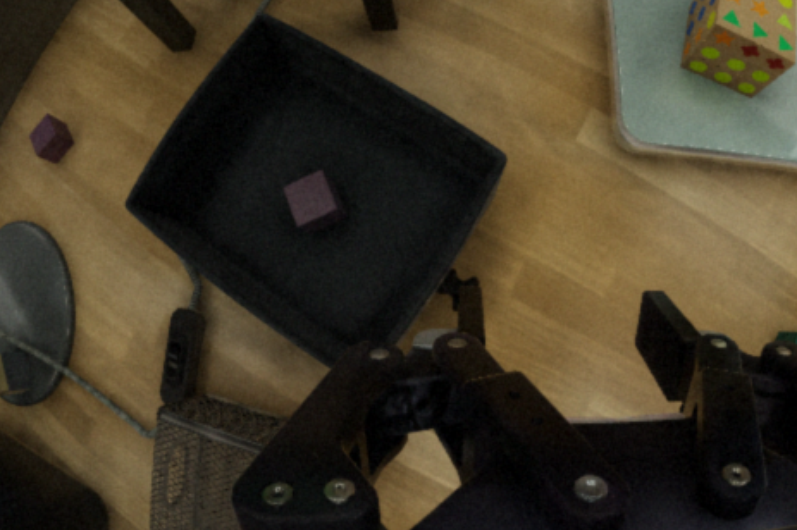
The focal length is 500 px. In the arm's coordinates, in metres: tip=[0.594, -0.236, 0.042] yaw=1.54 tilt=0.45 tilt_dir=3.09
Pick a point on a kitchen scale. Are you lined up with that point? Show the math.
Kitchen scale: at (794, 140)
Where the gripper would land: (518, 312)
Gap right in the picture ≈ 0.189 m
Gap up in the picture ≈ 0.115 m
Picture right, in the arm's axes = (cos(yaw), sin(yaw)) = (cos(1.54), sin(1.54)) = (0.031, 1.000)
Picture up, in the arm's axes = (-sin(yaw), cos(yaw)) = (-1.000, 0.031)
Move = gap right * picture right + gap up * picture up = 0.189 * (0.031, 1.000) + 0.115 * (-1.000, 0.031) = (-0.109, 0.193) m
Goal = tip + move = (0.594, -0.236) + (-0.109, 0.193) = (0.485, -0.043) m
Length of the move = sqrt((-0.109)^2 + 0.193^2) = 0.222 m
Lined up (within 0.02 m)? 0.222 >= 0.02, so no
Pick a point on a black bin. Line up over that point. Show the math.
Black bin: at (228, 159)
Where the gripper would land: (518, 312)
Gap right in the picture ≈ -0.187 m
Gap up in the picture ≈ 0.088 m
Picture right, in the arm's axes = (cos(yaw), sin(yaw)) = (cos(1.54), sin(1.54)) = (0.031, 1.000)
Picture up, in the arm's axes = (-sin(yaw), cos(yaw)) = (-1.000, 0.031)
Move = gap right * picture right + gap up * picture up = -0.187 * (0.031, 1.000) + 0.088 * (-1.000, 0.031) = (-0.094, -0.184) m
Goal = tip + move = (0.594, -0.236) + (-0.094, -0.184) = (0.500, -0.420) m
Length of the move = sqrt((-0.094)^2 + (-0.184)^2) = 0.207 m
Lined up before the move (within 0.02 m)? 0.207 >= 0.02, so no
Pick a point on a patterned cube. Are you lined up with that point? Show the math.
Patterned cube: at (742, 18)
Where the gripper would land: (518, 312)
Gap right in the picture ≈ 0.122 m
Gap up in the picture ≈ 0.165 m
Picture right, in the arm's axes = (cos(yaw), sin(yaw)) = (cos(1.54), sin(1.54)) = (0.031, 1.000)
Picture up, in the arm's axes = (-sin(yaw), cos(yaw)) = (-1.000, 0.031)
Move = gap right * picture right + gap up * picture up = 0.122 * (0.031, 1.000) + 0.165 * (-1.000, 0.031) = (-0.161, 0.127) m
Goal = tip + move = (0.594, -0.236) + (-0.161, 0.127) = (0.433, -0.109) m
Length of the move = sqrt((-0.161)^2 + 0.127^2) = 0.205 m
Lined up (within 0.02 m)? 0.205 >= 0.02, so no
